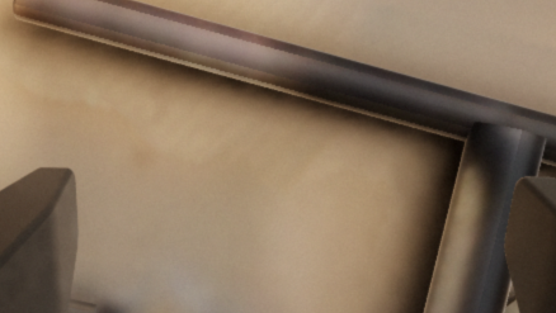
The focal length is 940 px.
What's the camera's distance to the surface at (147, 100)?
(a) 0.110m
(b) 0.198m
(b) 0.198m
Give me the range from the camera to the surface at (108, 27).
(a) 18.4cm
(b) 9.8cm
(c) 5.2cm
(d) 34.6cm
(a) 18.4cm
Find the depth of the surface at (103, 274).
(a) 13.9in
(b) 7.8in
(b) 7.8in
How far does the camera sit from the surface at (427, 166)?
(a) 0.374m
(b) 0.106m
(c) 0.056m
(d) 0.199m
(d) 0.199m
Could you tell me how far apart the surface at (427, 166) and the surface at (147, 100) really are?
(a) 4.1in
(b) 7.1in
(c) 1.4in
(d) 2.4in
(d) 2.4in
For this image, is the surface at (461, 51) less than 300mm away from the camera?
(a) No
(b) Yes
(b) Yes
